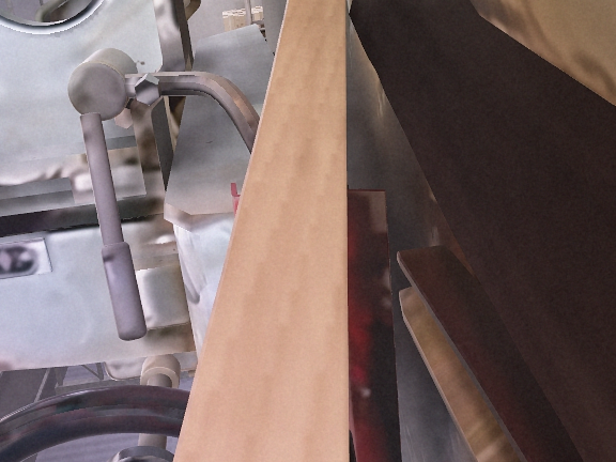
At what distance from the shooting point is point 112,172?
49.2 centimetres

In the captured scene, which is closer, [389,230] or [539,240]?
[539,240]

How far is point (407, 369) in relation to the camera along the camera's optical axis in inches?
21.09

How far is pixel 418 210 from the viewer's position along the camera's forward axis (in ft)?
1.415

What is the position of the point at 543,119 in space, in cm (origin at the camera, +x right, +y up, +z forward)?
(6.3, 3.0, 19.2)

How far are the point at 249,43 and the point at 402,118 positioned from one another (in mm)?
821

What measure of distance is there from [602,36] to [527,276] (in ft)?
0.308

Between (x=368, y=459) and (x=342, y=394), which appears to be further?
(x=368, y=459)

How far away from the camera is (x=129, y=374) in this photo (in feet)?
1.842

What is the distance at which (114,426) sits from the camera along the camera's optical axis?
13.24 inches

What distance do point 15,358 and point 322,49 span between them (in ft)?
1.413

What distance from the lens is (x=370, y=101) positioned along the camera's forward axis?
535 millimetres

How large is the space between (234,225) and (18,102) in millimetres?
435

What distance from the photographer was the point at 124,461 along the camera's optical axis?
1.397 feet

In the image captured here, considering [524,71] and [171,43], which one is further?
[171,43]

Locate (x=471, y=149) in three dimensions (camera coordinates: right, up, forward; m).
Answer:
(0.054, 0.027, 0.234)

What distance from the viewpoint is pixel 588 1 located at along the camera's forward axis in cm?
10.6
